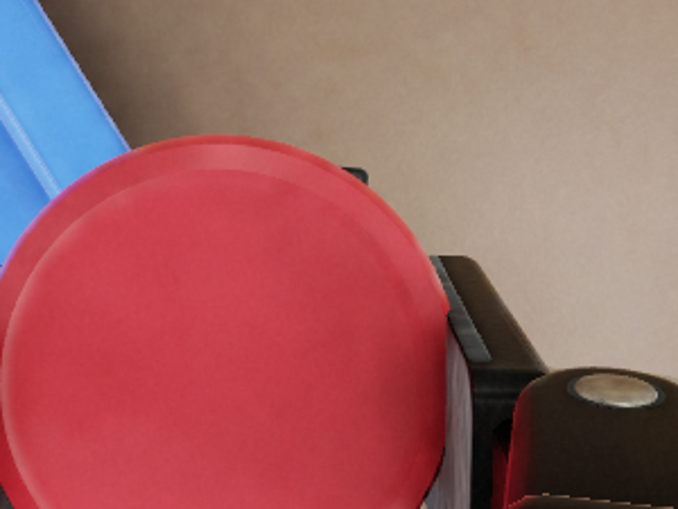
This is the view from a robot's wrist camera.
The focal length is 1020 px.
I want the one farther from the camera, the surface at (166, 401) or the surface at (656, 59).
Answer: the surface at (656, 59)
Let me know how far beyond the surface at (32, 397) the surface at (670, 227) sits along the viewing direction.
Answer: about 15.7 cm
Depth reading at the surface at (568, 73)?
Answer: about 23.6 cm
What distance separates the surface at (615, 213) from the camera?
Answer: about 24.0 cm
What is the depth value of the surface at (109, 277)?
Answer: about 8.2 cm
